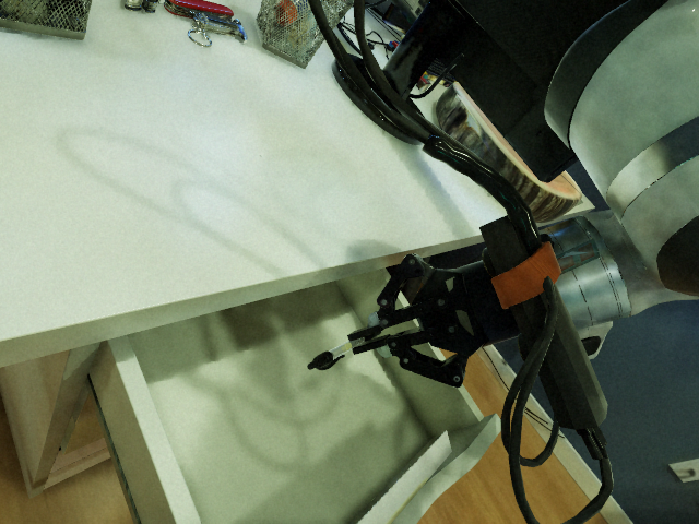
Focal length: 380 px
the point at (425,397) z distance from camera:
18.3 inches
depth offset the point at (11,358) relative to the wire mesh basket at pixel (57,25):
-4.4 inches
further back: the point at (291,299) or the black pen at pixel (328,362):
The point at (291,299)
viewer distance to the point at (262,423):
13.9 inches
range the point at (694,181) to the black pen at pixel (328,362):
10.7 inches
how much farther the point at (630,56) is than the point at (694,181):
1.3 inches
